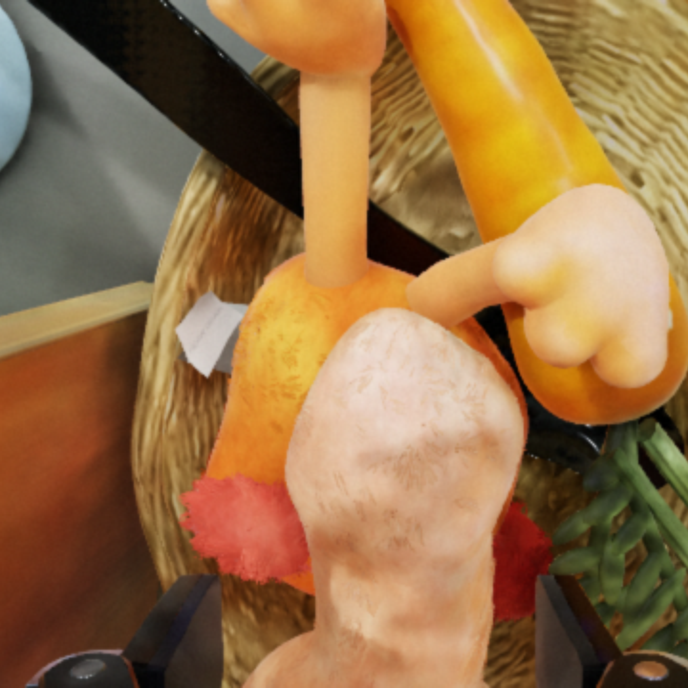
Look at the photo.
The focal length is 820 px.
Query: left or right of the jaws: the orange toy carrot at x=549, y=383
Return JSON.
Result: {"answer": "right"}
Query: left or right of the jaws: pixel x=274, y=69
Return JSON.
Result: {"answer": "left"}
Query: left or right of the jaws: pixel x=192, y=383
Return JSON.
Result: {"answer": "left"}
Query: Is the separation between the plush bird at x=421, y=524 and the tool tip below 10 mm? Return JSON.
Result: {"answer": false}
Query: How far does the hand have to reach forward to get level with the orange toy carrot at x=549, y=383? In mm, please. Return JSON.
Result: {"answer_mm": 26}
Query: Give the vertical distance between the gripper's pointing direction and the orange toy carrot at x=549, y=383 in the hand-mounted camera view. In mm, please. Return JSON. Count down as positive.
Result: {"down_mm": -44}
